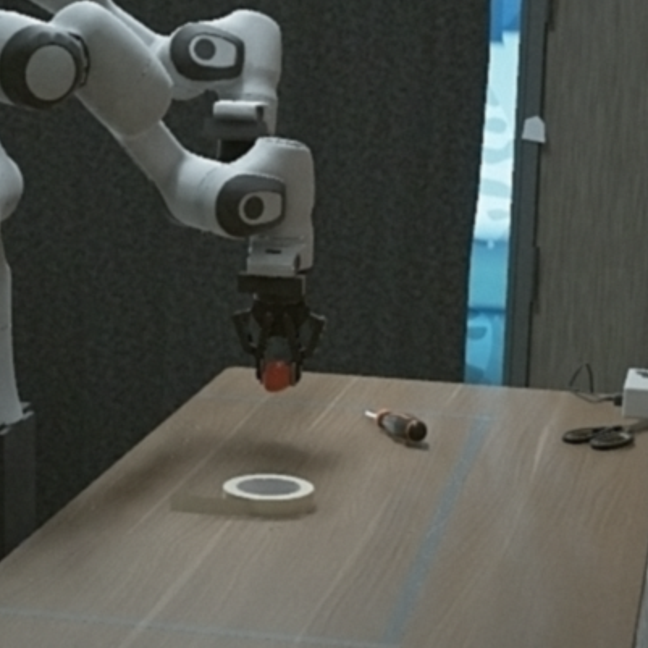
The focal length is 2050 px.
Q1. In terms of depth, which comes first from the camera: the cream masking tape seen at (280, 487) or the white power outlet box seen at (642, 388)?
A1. The cream masking tape.

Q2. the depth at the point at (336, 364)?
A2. 4.60 metres.

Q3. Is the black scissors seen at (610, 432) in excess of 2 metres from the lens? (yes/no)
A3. Yes.

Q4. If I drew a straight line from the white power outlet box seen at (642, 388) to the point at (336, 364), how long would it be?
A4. 1.53 metres.

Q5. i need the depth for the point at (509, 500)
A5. 2.70 metres.

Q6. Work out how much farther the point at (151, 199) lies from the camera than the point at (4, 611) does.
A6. 2.38 metres.

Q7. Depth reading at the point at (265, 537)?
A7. 2.51 metres.

